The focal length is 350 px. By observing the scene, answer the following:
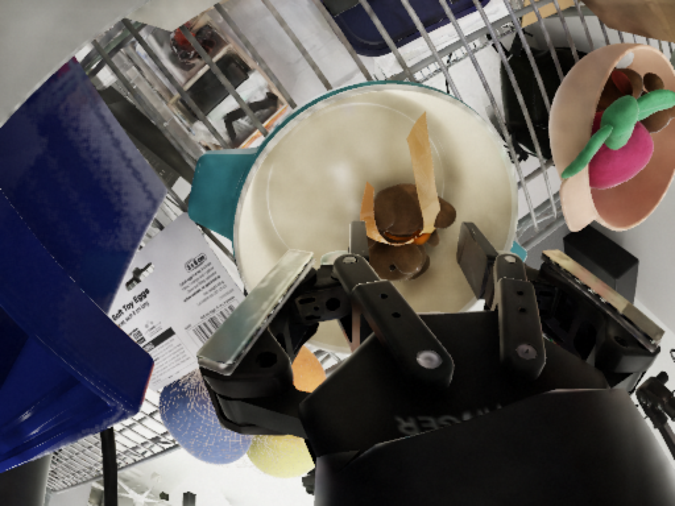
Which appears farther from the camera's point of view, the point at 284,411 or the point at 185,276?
the point at 185,276

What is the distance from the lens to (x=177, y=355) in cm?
18.7

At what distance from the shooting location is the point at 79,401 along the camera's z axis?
0.197ft

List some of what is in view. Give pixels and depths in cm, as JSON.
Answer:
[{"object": "plush beet toy", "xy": [618, 140], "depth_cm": 12.9}]

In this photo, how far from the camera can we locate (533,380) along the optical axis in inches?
2.82

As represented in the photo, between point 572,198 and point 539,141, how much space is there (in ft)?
2.876

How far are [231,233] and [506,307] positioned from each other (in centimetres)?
10.0

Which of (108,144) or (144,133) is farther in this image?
(144,133)

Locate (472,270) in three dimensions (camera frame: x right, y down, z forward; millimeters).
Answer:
(61, 8, 148)

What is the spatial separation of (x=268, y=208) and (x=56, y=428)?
0.475 ft

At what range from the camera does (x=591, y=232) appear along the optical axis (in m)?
1.118

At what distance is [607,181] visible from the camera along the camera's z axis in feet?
0.536

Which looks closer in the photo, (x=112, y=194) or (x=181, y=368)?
(x=112, y=194)

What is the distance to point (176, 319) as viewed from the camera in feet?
0.597

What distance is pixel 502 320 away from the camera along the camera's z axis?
87mm

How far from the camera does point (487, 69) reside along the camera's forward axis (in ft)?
2.778

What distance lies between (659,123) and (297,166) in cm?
22.1

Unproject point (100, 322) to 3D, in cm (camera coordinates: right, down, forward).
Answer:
(-5.0, 1.5, 6.1)
